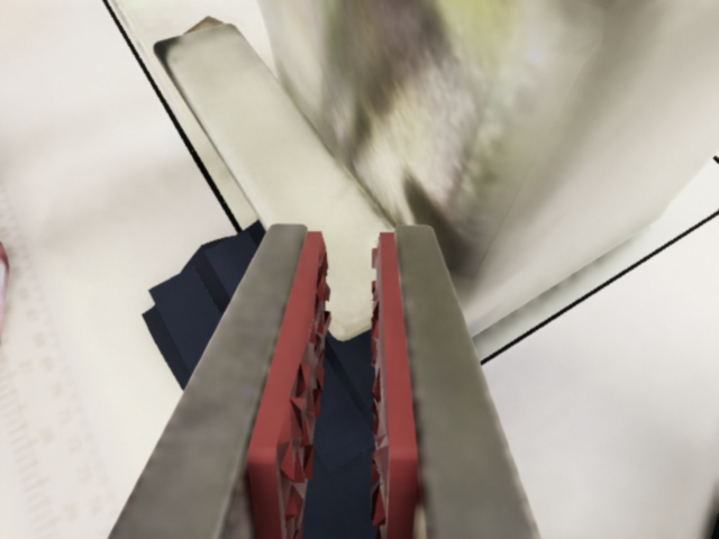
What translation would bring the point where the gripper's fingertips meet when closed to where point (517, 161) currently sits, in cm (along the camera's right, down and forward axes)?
(2.5, -1.8, 0.2)

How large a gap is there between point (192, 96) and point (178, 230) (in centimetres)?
6.9

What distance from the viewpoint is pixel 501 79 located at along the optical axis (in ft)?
0.221

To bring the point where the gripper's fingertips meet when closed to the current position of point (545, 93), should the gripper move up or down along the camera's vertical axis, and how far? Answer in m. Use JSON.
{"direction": "up", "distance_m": 0.025}

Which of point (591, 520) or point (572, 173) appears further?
point (591, 520)

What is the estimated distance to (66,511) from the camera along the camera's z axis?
0.485 ft

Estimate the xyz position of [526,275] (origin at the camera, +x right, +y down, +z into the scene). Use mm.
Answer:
(43, 2, 131)

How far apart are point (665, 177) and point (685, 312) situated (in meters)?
0.065

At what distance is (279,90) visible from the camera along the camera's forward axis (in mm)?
139

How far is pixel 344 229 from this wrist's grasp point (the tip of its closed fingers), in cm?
4.4

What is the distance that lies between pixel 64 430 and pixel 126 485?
2.8 centimetres

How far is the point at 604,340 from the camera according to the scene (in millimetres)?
172

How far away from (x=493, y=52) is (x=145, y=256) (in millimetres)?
157

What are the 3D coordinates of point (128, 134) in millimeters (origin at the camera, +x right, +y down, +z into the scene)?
(-98, -58, 214)

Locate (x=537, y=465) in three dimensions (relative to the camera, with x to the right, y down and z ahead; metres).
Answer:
(0.054, 0.060, 0.154)

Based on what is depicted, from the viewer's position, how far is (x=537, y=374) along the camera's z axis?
0.546 ft

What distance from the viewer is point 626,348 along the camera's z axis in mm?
171

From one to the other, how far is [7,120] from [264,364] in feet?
0.779

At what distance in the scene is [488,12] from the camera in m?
0.064

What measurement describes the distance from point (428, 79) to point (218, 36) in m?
0.095

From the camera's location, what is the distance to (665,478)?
5.98 inches

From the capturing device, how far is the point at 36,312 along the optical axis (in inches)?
6.95

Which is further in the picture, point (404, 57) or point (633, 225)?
point (633, 225)

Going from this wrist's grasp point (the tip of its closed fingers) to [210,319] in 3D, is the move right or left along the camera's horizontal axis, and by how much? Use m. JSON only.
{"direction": "left", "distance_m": 0.048}

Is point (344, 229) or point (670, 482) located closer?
point (344, 229)

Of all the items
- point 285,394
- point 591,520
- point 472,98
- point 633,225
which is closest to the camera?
point 285,394

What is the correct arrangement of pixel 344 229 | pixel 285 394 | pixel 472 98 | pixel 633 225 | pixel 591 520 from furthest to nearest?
pixel 633 225
pixel 591 520
pixel 344 229
pixel 472 98
pixel 285 394
